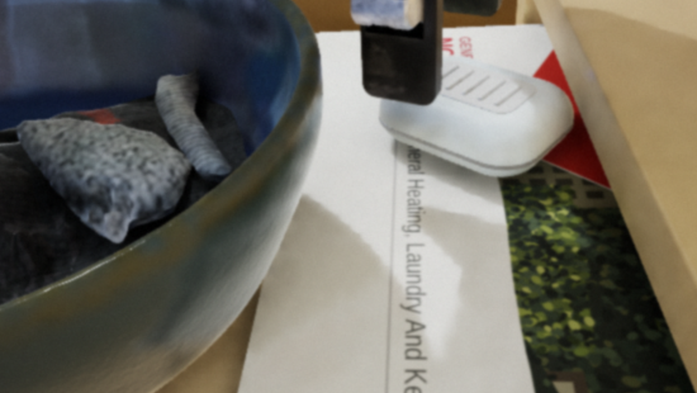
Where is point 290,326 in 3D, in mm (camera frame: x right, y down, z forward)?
(-15, 33, 198)

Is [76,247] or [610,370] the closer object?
[610,370]

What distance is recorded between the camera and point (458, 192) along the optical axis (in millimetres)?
239

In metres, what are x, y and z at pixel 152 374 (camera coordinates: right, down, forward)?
(-0.039, 0.036, 0.156)

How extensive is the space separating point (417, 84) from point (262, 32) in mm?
48

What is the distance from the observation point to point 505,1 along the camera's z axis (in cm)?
44.6

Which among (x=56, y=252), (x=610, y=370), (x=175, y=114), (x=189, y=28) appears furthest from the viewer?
(x=189, y=28)

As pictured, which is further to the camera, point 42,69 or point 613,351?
point 42,69

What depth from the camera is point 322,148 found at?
0.262 metres

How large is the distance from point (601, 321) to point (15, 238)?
147 millimetres

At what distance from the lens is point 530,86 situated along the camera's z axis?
0.810 ft

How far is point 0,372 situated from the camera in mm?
124

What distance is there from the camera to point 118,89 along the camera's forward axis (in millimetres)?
264

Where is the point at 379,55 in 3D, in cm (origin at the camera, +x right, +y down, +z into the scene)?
(0.9, -4.0, 22.0)

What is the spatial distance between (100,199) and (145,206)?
0.63 inches

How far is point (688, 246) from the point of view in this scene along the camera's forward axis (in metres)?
0.166

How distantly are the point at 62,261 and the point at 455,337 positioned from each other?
10.2cm

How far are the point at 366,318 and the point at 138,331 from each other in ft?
0.242

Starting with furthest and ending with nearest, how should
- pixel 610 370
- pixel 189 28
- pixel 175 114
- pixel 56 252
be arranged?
pixel 189 28 → pixel 175 114 → pixel 56 252 → pixel 610 370

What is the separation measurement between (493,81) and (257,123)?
7.8 centimetres

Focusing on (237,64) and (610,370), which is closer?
(610,370)

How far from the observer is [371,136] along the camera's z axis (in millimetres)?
267

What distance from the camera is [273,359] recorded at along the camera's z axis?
0.622 ft
